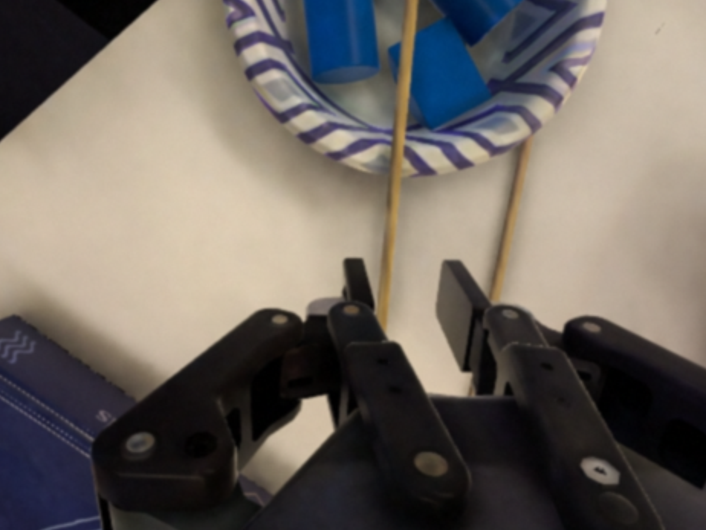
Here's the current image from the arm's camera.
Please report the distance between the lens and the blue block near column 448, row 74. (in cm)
21 cm
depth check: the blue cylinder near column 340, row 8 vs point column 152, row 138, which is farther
Point column 152, row 138
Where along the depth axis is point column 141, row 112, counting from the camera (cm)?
22 cm
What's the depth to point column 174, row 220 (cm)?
23 cm
